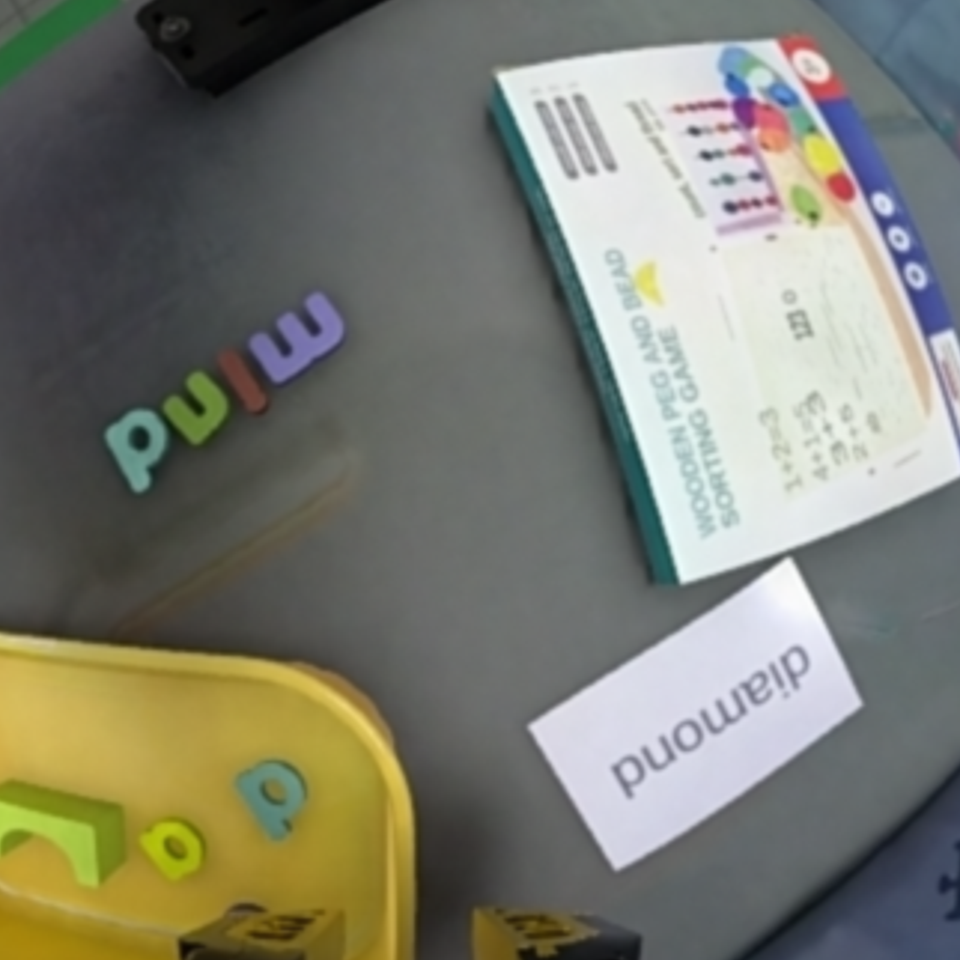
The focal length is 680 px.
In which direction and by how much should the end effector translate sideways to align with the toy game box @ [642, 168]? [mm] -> Looks like 91 mm right.
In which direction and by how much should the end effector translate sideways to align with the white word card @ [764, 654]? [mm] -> Looks like 141 mm right.
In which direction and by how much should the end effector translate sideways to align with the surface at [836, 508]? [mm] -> Looks like 156 mm right.
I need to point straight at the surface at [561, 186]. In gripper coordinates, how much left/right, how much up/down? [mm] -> You'd move 58 mm right and 242 mm up.
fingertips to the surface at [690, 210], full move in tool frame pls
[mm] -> The gripper should go 108 mm right, 234 mm up and 42 mm forward.
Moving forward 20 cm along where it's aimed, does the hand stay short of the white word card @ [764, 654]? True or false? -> false
